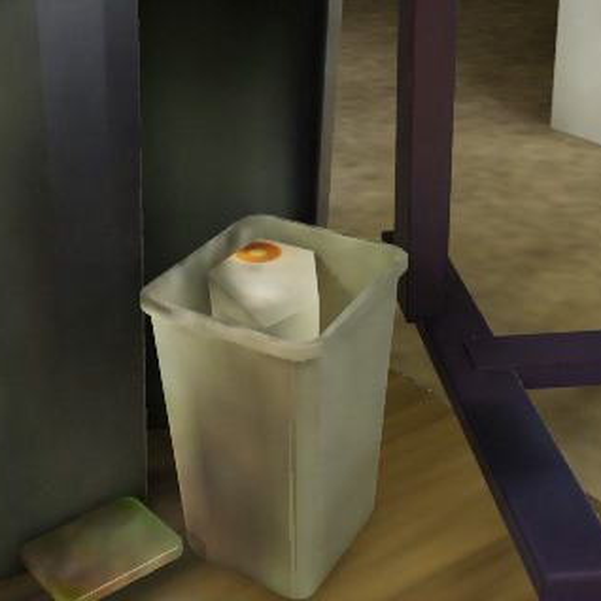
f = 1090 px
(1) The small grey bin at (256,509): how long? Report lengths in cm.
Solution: 33.5
